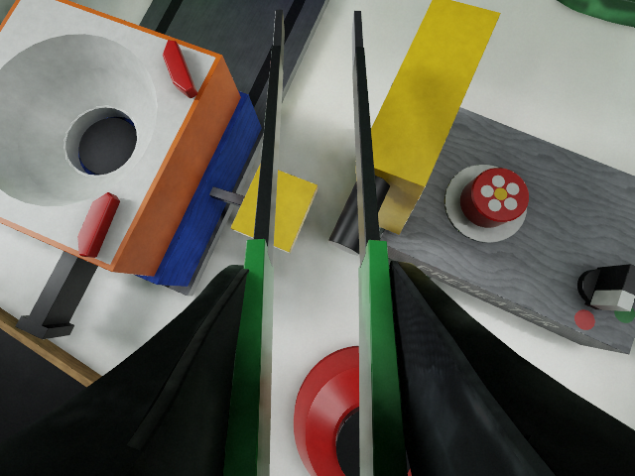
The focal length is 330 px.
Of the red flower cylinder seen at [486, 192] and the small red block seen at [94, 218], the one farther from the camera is the red flower cylinder.
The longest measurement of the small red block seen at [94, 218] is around 1.4 in.
